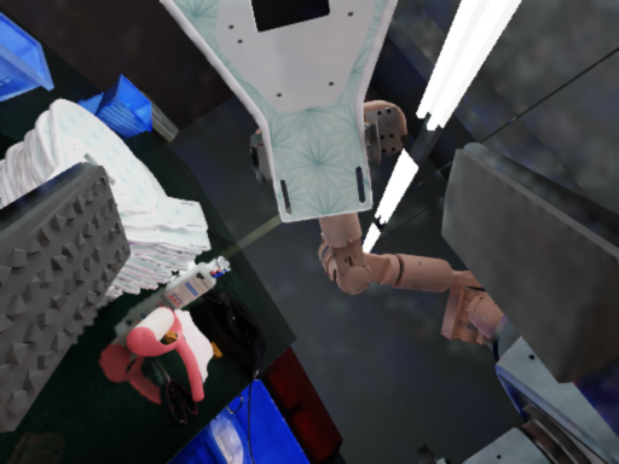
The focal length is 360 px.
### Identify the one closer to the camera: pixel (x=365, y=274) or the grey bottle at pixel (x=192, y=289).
Looks like pixel (x=365, y=274).

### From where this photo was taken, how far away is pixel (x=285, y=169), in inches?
10.1 inches.

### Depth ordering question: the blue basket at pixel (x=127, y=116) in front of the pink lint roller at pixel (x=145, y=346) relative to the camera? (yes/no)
no

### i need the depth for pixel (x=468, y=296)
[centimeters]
Its depth is about 81.0 centimeters.

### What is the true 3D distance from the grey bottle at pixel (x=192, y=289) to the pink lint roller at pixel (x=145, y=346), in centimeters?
Roughly 24.6 centimeters in a straight line.

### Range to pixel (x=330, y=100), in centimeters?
Roughly 24.3 centimeters.

